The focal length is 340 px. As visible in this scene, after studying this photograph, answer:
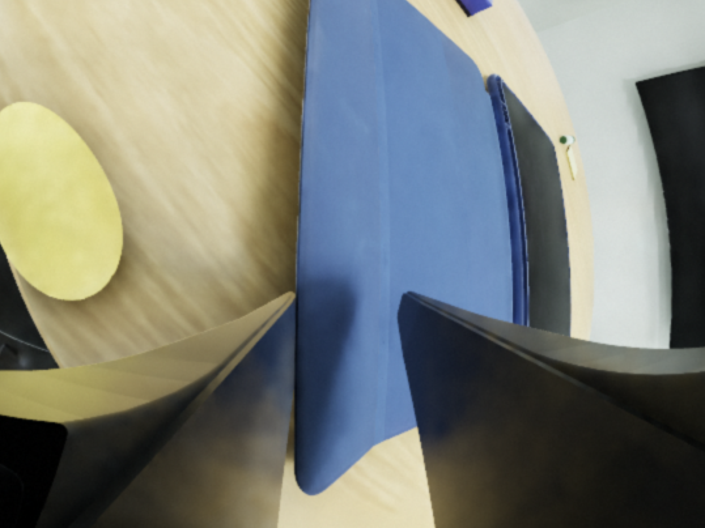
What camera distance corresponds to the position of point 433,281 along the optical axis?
6.35 inches

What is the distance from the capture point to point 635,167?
1.172 metres

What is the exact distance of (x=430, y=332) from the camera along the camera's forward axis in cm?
7.0

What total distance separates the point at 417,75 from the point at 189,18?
12.7cm

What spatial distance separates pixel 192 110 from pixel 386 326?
0.350 feet

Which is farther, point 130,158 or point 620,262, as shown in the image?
point 620,262

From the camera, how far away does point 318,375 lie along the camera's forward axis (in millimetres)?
91

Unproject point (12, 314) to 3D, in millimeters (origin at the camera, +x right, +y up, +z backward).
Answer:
(-308, -51, -197)

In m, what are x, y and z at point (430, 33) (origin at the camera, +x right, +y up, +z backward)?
(0.057, 0.157, -0.193)

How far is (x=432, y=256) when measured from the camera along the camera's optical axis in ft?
0.531

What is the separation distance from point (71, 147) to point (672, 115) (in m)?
1.788

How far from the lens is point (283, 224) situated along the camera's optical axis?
0.111m

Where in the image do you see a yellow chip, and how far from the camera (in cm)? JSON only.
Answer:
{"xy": [51, 220], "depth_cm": 5.8}

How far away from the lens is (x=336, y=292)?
0.102 m

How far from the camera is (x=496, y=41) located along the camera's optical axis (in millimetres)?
316

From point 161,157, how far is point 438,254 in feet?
0.427

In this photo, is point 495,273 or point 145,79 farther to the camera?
point 495,273

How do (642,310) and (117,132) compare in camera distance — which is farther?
(642,310)
